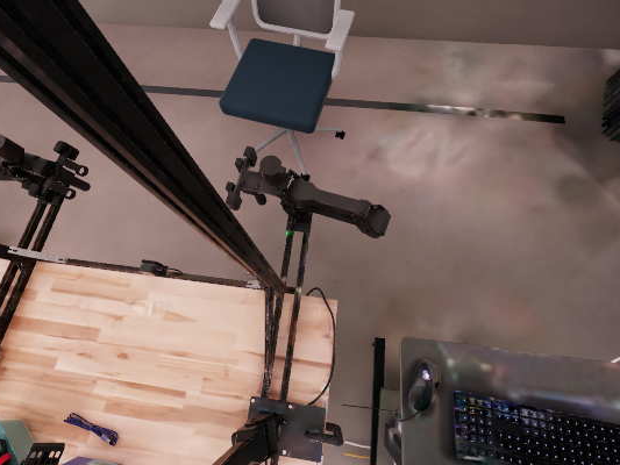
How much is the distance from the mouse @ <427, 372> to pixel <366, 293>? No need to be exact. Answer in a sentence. They're about 99 centimeters apart.
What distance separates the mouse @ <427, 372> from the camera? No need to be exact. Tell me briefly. 73 centimeters or so.
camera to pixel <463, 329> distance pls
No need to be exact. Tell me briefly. Maybe 164 centimeters.
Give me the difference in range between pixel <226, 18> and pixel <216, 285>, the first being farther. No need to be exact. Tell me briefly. Approximately 45 centimeters.
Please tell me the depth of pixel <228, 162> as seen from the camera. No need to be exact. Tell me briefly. Maybe 204 centimeters.
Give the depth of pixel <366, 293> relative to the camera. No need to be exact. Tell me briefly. Looks like 172 centimeters.
